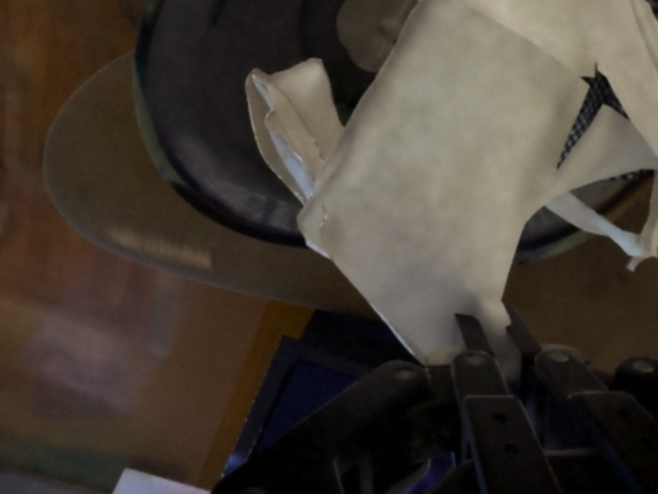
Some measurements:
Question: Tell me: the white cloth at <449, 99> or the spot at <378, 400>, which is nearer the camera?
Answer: the spot at <378, 400>

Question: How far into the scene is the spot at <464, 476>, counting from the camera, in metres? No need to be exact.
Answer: about 0.09 m

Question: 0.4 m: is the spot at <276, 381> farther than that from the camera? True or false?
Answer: true

